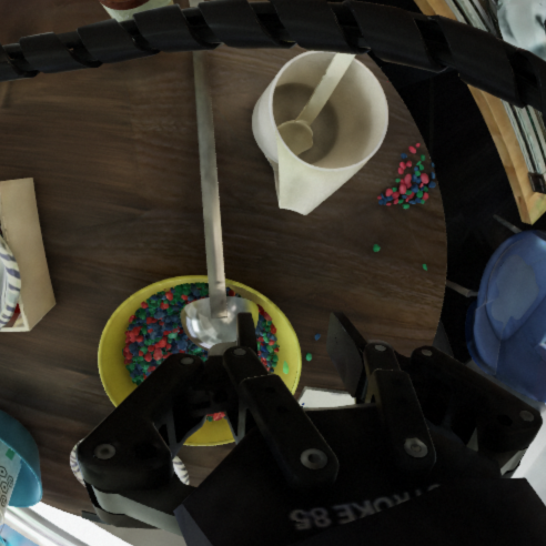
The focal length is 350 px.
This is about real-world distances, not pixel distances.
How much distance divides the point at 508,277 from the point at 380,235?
1397mm

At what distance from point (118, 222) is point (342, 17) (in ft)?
0.930

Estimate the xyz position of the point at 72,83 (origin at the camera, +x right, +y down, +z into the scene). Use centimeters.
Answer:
(-17.4, -17.6, 24.4)

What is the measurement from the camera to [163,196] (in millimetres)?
293

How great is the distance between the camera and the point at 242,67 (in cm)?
26.9

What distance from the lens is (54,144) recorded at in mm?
258

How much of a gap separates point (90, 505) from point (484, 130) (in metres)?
1.996

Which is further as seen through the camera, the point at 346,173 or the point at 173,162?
the point at 173,162

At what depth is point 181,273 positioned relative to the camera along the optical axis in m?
0.317

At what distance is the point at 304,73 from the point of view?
0.782ft

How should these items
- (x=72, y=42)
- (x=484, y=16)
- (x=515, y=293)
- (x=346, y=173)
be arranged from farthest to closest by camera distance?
(x=515, y=293) > (x=484, y=16) > (x=346, y=173) > (x=72, y=42)

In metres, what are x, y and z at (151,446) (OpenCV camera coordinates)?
(-0.028, 0.042, 0.072)

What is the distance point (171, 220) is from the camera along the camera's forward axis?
30.0cm

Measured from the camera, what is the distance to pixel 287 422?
7.8 centimetres

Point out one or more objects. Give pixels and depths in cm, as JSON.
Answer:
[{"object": "silver ladle", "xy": [215, 314], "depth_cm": 24.7}, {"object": "yellow bowl", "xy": [113, 377], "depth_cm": 27.8}]

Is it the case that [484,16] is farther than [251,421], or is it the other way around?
[484,16]

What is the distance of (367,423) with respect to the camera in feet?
0.291

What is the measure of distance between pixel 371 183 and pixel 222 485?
307mm
